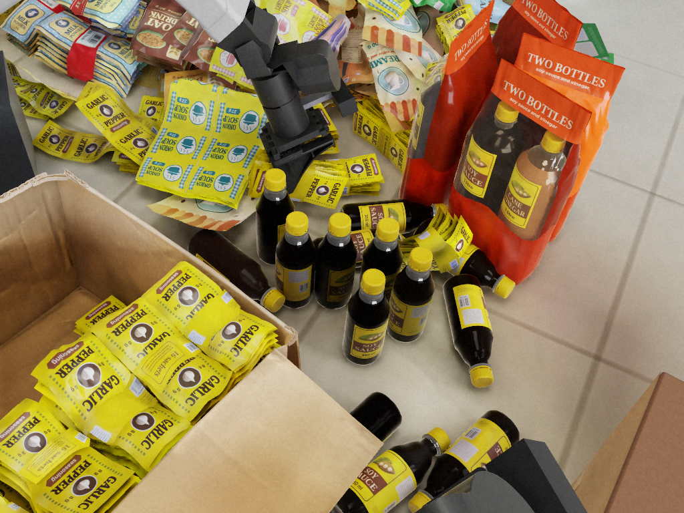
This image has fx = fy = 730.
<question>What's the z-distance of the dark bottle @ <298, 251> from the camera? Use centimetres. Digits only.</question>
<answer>101.4</answer>
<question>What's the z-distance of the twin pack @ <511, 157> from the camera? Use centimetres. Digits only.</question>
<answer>100.7</answer>
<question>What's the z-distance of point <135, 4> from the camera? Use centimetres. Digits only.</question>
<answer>135.1</answer>
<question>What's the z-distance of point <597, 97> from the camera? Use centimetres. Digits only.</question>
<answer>102.8</answer>
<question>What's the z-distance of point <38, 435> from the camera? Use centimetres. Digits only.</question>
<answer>70.0</answer>
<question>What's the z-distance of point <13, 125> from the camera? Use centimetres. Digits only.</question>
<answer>110.8</answer>
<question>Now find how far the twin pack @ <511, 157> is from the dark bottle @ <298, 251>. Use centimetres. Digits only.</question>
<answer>32.1</answer>
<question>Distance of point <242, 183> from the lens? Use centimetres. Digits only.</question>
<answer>118.0</answer>
